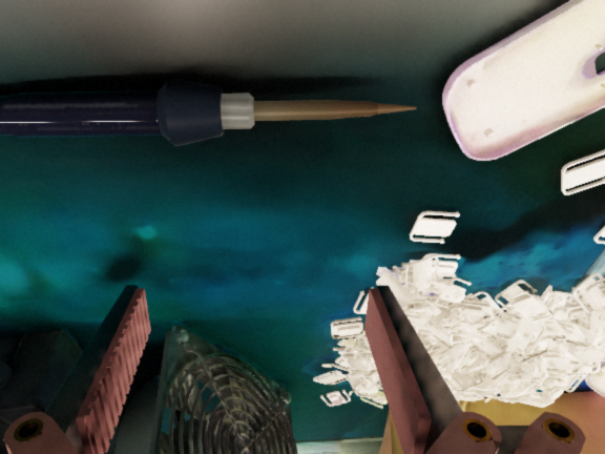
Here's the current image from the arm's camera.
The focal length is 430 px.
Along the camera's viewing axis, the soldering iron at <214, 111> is 14.5 centimeters out.
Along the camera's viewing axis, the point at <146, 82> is 15.6 centimeters out.
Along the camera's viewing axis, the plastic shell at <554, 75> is 17.3 centimeters out.
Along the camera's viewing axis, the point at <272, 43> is 15.2 centimeters out.
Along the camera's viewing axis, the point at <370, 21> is 15.2 centimeters out.
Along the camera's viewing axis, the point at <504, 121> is 18.4 centimeters out.
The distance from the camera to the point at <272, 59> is 15.6 centimeters.
